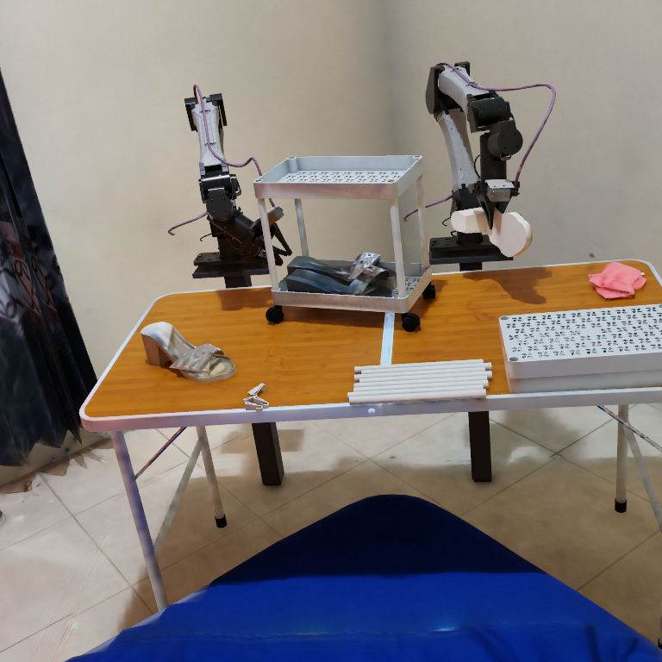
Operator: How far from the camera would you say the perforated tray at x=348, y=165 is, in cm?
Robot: About 196 cm.
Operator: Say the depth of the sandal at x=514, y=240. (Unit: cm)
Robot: About 185 cm.
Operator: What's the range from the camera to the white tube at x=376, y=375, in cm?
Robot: About 169 cm.
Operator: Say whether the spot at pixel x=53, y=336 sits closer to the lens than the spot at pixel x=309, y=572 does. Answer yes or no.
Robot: No.
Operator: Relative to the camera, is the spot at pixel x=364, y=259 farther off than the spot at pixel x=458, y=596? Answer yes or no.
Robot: Yes.
